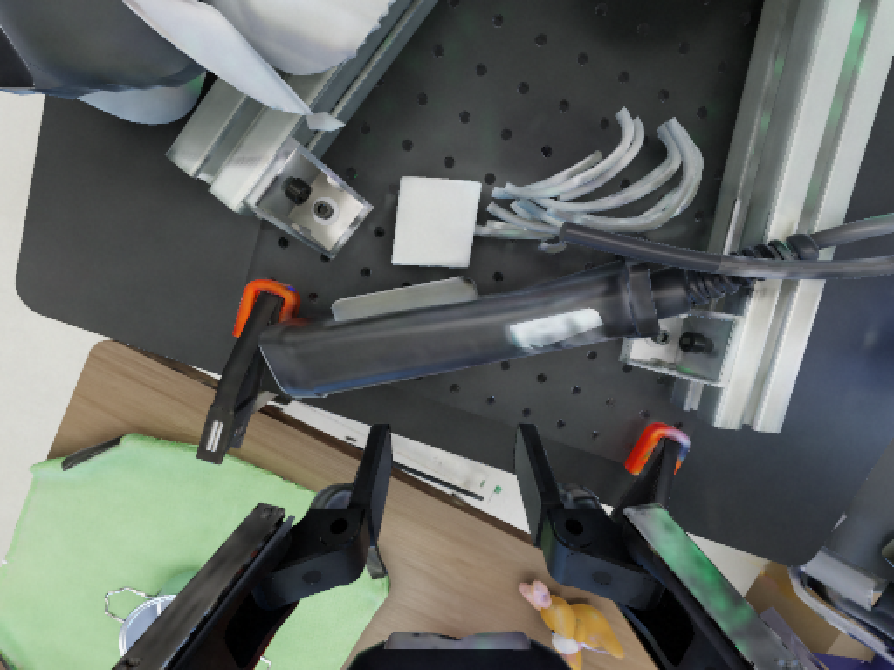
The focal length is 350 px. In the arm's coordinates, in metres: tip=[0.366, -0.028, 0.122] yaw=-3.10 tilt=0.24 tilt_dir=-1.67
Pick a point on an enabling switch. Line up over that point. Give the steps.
Enabling switch: pixel (495, 330)
Spot straight below the gripper: (446, 378)
Gap right in the image ~ 0.023 m
Gap up in the image ~ 0.040 m
Image right, in the arm's axes = (cos(yaw), sin(yaw)) = (cos(-3.10), sin(-3.10)) = (-0.999, -0.042)
Image up, in the arm's axes = (-sin(yaw), cos(yaw)) = (0.042, -0.999)
Move = gap right * image right + gap up * image up = 0.023 * (-0.999, -0.042) + 0.040 * (0.042, -0.999) = (-0.021, -0.041) m
Goal = tip + move = (0.366, -0.028) + (-0.021, -0.041) = (0.345, -0.069) m
Distance to move = sqrt((-0.021)**2 + (-0.041)**2) = 0.046 m
Already lined up (within 0.02 m)? 0.046 >= 0.02, so no
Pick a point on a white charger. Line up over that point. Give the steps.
White charger: pixel (432, 203)
Spot straight below the gripper: (446, 378)
Gap right in the image ~ -0.008 m
Gap up in the image ~ 0.103 m
Image right, in the arm's axes = (cos(yaw), sin(yaw)) = (cos(-3.10), sin(-3.10)) = (-0.999, -0.042)
Image up, in the arm's axes = (-sin(yaw), cos(yaw)) = (0.042, -0.999)
Move = gap right * image right + gap up * image up = -0.008 * (-0.999, -0.042) + 0.103 * (0.042, -0.999) = (0.012, -0.103) m
Goal = tip + move = (0.366, -0.028) + (0.012, -0.103) = (0.378, -0.131) m
Distance to move = sqrt(0.012**2 + (-0.103)**2) = 0.104 m
Already lined up (within 0.02 m)? 0.104 >= 0.02, so no
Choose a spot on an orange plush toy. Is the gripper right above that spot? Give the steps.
Orange plush toy: pixel (578, 625)
Spot straight below the gripper: (446, 378)
Gap right in the image ~ 0.110 m
Gap up in the image ~ -0.222 m
Image right, in the arm's axes = (cos(yaw), sin(yaw)) = (cos(-3.10), sin(-3.10)) = (-0.999, -0.042)
Image up, in the arm's axes = (-sin(yaw), cos(yaw)) = (0.042, -0.999)
Move = gap right * image right + gap up * image up = 0.110 * (-0.999, -0.042) + (-0.222) * (0.042, -0.999) = (-0.119, 0.217) m
Goal = tip + move = (0.366, -0.028) + (-0.119, 0.217) = (0.247, 0.189) m
Distance to move = sqrt((-0.119)**2 + 0.217**2) = 0.247 m
Lined up (within 0.02 m)? 0.247 >= 0.02, so no
